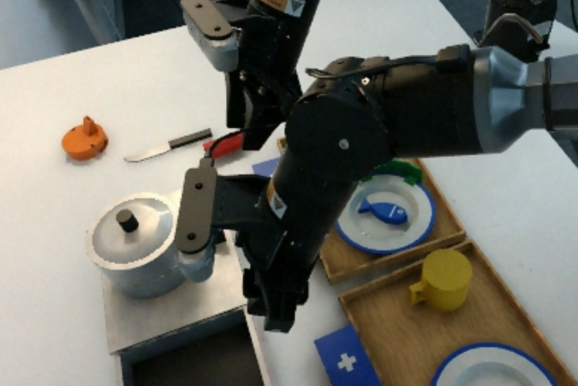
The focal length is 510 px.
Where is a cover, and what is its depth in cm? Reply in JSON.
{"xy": [131, 249], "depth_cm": 48.7}
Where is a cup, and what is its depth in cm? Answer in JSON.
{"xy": [452, 267], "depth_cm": 52.5}
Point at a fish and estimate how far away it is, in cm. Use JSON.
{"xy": [380, 212], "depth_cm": 61.3}
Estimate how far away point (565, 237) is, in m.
0.594
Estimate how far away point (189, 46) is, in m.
0.882
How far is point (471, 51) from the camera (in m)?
0.266
